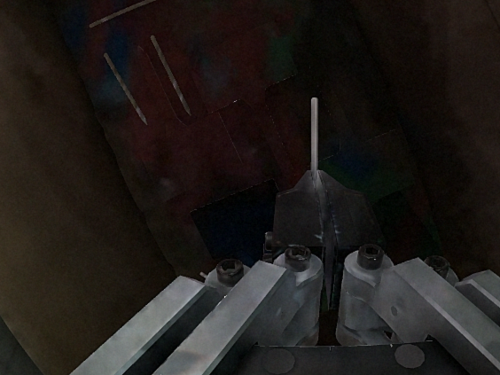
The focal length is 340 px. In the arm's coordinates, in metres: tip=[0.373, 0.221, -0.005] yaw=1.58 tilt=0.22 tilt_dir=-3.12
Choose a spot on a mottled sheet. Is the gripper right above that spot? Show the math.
Mottled sheet: at (382, 167)
Going straight down, the gripper lands at: (305, 148)
Offset right in the picture ≈ 0.049 m
Offset up in the picture ≈ -0.010 m
Picture right, in the arm's axes = (cos(yaw), sin(yaw)) = (cos(1.58), sin(1.58)) = (-0.009, 1.000)
Picture up, in the arm's axes = (-sin(yaw), cos(yaw)) = (-1.000, -0.009)
Move = offset right * picture right + offset up * picture up = 0.049 * (-0.009, 1.000) + (-0.010) * (-1.000, -0.009) = (0.010, 0.049) m
New position = tip + move = (0.373, 0.221) + (0.010, 0.049) = (0.383, 0.270) m
Length of the move = sqrt(0.010^2 + 0.049^2) = 0.050 m
Lined up (within 0.02 m)? 0.050 >= 0.02, so no
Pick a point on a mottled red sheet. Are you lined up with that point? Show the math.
Mottled red sheet: at (248, 65)
Going straight down, the gripper lands at: (305, 148)
Offset right in the picture ≈ -0.036 m
Offset up in the picture ≈ 0.054 m
Picture right, in the arm's axes = (cos(yaw), sin(yaw)) = (cos(1.58), sin(1.58)) = (-0.009, 1.000)
Picture up, in the arm's axes = (-sin(yaw), cos(yaw)) = (-1.000, -0.009)
Move = offset right * picture right + offset up * picture up = -0.036 * (-0.009, 1.000) + 0.054 * (-1.000, -0.009) = (-0.054, -0.036) m
New position = tip + move = (0.373, 0.221) + (-0.054, -0.036) = (0.319, 0.185) m
Length of the move = sqrt((-0.054)^2 + (-0.036)^2) = 0.065 m
Lined up (within 0.02 m)? 0.065 >= 0.02, so no
